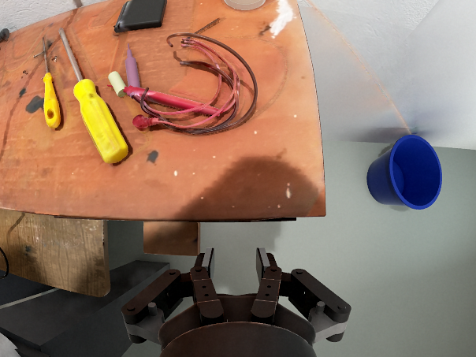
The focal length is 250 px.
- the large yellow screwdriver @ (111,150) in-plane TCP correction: Left 4.3 inches; up 3.8 inches.
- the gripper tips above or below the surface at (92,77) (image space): Below.
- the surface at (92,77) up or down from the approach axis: Up.
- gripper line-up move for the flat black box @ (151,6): Left 4.1 inches; up 10.8 inches.
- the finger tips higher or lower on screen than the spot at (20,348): Higher.
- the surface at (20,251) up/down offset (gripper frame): Down 3.8 inches.
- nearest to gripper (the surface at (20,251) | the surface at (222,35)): The surface at (222,35).
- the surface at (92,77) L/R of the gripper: Left.
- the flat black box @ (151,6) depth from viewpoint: 10.1 inches.
